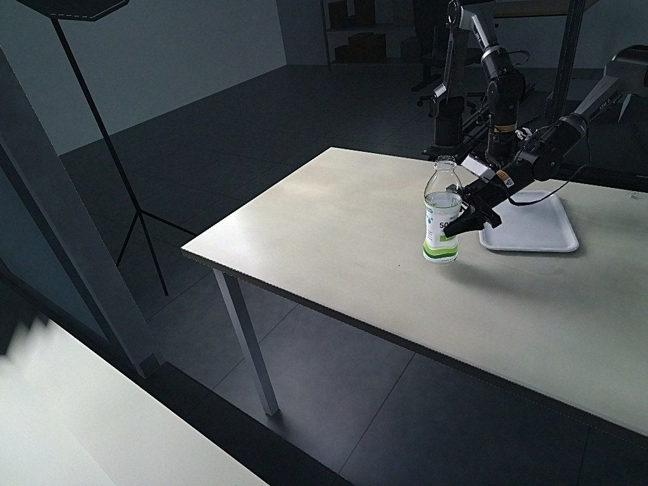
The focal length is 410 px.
1. The spot at pixel x=330, y=183 or the clear bottle at x=438, y=189: which one is farther away from the camera? Reply in plain English.
The spot at pixel x=330, y=183 is farther.
2. How far does the camera sit from the spot at pixel x=568, y=233? Answer in cm. Reply in plain English.
Roughly 90.9 cm from the viewpoint.
3. Any idea how far the clear bottle at x=438, y=189 is from the spot at pixel x=631, y=420? Answer in cm. Reply in plain English.
45.0 cm or so.
4. What distance separates the spot at pixel x=578, y=345 from the camera? Answer in cm. Reply in plain English.
The depth is 67.7 cm.
5. Guess how far the spot at pixel x=631, y=420 is from the lens. Answer in cm. Reply in plain English.
Close to 56.7 cm.
6. Q: distance between the spot at pixel x=450, y=350 and the spot at pixel x=578, y=345? Answer in cm. Reply in plain English.
It's about 20.4 cm.
